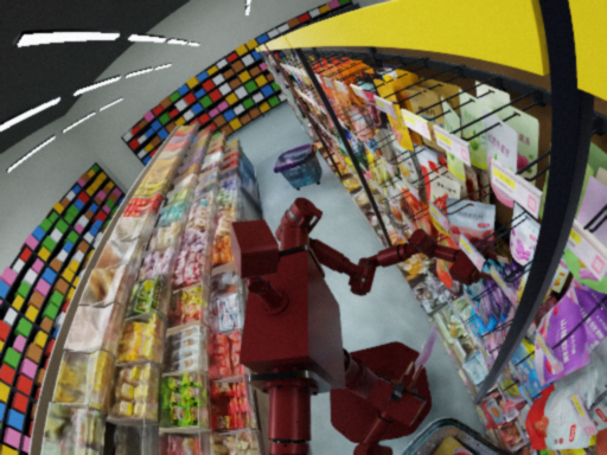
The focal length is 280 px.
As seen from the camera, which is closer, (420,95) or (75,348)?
(420,95)

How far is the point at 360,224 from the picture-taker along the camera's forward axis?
8.445 ft

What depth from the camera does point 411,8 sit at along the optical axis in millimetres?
227

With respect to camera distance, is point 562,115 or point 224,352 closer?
point 562,115

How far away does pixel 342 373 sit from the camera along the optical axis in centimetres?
69.5

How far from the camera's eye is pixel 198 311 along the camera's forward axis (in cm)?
148.7

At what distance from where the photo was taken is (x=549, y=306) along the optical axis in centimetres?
65.5

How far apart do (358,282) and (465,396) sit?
3.519 feet

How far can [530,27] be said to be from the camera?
112 mm

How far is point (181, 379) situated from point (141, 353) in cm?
23.7

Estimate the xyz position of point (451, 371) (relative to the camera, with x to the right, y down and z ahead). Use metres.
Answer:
(0.885, 0.863, 1.341)

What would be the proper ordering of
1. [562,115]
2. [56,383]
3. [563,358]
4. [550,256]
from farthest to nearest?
1. [56,383]
2. [563,358]
3. [550,256]
4. [562,115]

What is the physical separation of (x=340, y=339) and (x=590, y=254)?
0.705 metres

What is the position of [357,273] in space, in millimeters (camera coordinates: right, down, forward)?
(202, 171, 1014)

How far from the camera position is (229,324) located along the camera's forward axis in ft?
5.083

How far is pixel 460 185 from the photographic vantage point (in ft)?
2.670

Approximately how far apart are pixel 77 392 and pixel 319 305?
123.3cm
